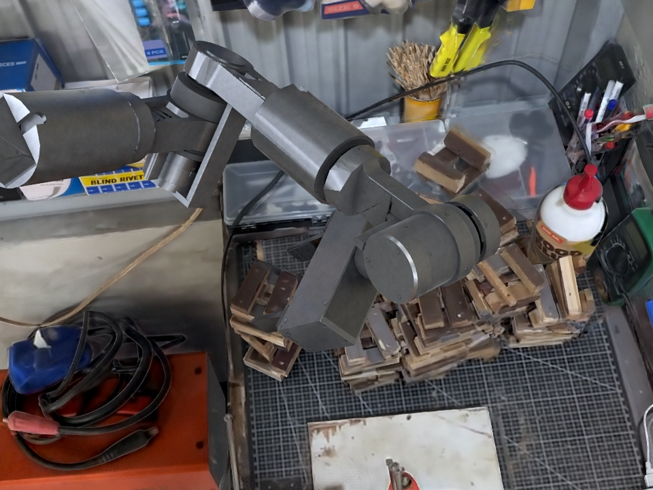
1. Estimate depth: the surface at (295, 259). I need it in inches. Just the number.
46.3
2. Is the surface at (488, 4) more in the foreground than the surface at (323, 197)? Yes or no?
No
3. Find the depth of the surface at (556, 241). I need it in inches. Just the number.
40.7
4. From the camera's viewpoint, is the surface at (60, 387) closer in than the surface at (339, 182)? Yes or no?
No
